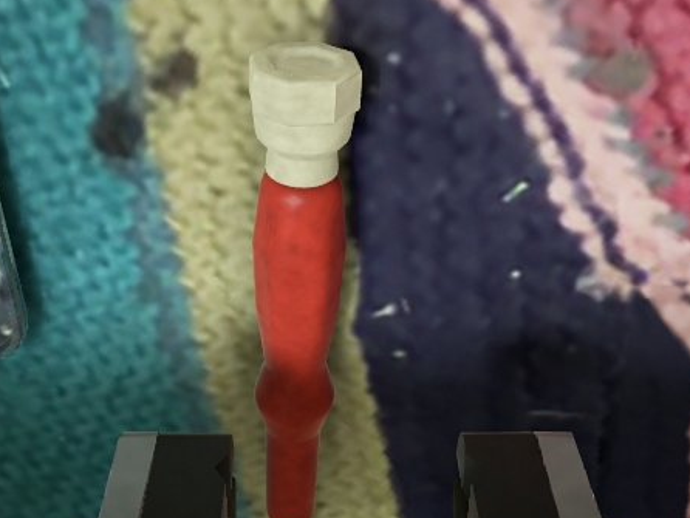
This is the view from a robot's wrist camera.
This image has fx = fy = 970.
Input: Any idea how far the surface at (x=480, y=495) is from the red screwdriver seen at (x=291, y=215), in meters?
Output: 0.046 m.
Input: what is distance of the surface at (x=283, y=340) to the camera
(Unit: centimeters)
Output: 15.1 cm.
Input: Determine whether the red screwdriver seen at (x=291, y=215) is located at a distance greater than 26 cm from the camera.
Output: No.
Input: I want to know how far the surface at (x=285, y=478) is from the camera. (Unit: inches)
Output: 6.7 in.
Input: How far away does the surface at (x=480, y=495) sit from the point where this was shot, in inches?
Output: 4.7 in.
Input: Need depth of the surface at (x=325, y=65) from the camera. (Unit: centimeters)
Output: 13.2 cm.
